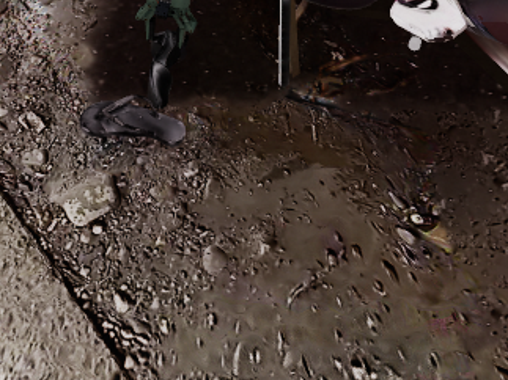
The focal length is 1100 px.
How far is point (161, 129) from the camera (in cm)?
247.3
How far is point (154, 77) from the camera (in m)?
2.462
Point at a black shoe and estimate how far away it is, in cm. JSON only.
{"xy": [162, 85], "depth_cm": 246.4}
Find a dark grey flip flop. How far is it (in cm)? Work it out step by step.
Location: (164, 126)
Opposite edges: (83, 111), (183, 124)
Span in pixels = √((183 - 83)² + (124 - 111)²) = 101 px
True span ≈ 22.8 cm
Distance = focal length × true span / span in pixels = 1100 × 22.8 / 101 = 248.3 cm
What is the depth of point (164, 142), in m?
2.463
